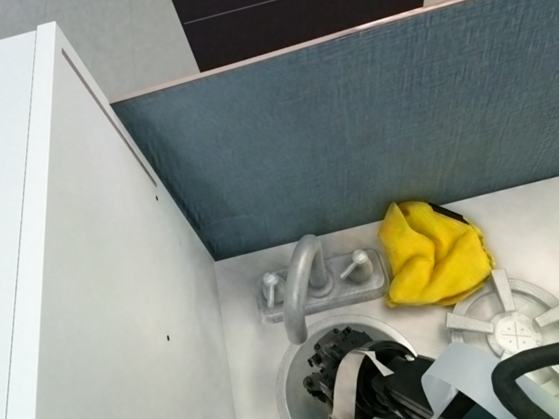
Compare the spout @ (294, 324) with the yellow cloth @ (441, 263): which one is closer to the camera?

The spout is closer.

Give an estimate of the distance between the spout @ (294, 324) and the tap handle @ (274, 286). (Unit: cm)

It's about 11.0 centimeters.

What's the depth of the tap handle @ (274, 286) in this frame? (Unit: cm)

The depth is 53.7 centimeters.

I'm checking: the spot at pixel (201, 270) further than 100 centimeters from the camera? Reply YES or NO.

NO

Could you work out the distance between the yellow cloth @ (441, 263) and the spot at pixel (224, 171)? (Unit: cm)

Just about 26.2 centimeters.

